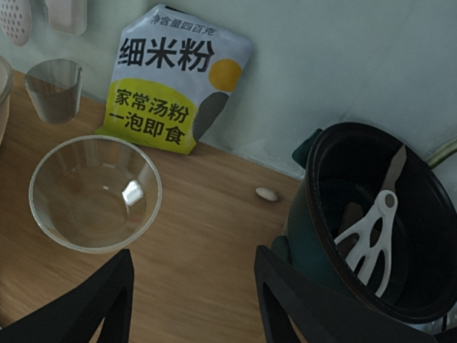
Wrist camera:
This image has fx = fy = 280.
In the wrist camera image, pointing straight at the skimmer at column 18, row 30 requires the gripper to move up.
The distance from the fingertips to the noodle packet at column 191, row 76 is 21.4 centimeters.
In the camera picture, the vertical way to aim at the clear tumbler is up.
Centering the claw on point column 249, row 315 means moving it 5.3 centimeters to the right and 16.4 centimeters down.
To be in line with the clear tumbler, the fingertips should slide 16.4 centimeters to the left.
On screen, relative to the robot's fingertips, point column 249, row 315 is lower.
